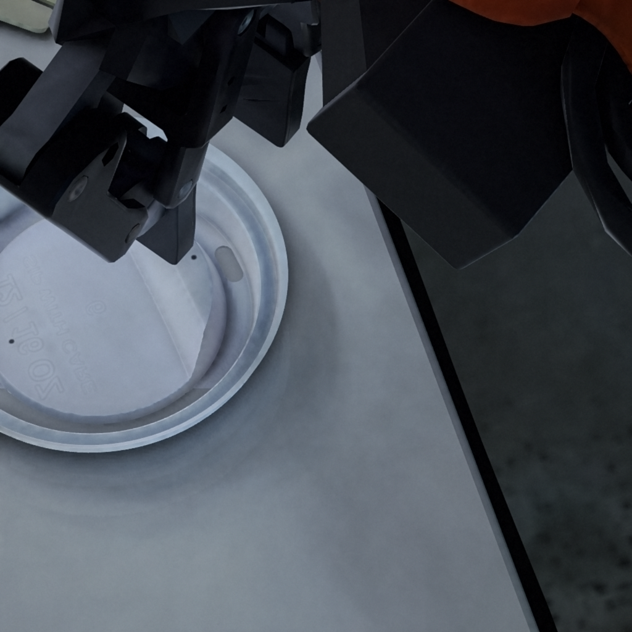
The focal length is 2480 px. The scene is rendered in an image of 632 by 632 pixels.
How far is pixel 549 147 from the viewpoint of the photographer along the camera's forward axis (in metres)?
0.388

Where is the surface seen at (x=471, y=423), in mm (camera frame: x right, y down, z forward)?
(45, 31, 724)

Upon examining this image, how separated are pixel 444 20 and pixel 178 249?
0.619 feet

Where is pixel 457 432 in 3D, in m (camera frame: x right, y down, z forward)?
(0.034, 0.028, 0.595)

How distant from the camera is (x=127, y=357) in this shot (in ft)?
1.974

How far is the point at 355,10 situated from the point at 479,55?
21 mm

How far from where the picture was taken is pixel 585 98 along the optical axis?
15.06 inches

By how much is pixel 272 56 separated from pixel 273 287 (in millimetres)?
68

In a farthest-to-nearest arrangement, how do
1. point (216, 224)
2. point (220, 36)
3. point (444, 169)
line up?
point (216, 224), point (220, 36), point (444, 169)

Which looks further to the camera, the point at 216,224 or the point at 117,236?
the point at 216,224

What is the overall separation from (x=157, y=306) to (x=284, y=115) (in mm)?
64

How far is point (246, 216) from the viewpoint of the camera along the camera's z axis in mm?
611

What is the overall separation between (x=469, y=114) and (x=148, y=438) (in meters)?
0.209

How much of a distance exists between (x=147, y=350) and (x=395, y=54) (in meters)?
0.232

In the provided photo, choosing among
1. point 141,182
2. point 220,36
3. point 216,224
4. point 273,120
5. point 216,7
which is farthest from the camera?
point 216,224

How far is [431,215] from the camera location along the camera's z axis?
394 mm

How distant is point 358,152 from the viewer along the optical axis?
39.3cm

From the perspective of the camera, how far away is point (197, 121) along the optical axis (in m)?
0.506

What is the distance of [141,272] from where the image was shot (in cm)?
61.3

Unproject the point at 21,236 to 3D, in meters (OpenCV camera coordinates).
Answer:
(-0.074, -0.020, 0.620)

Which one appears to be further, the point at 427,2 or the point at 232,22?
the point at 232,22

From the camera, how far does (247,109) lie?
1.915 ft

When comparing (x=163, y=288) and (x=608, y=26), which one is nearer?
(x=608, y=26)
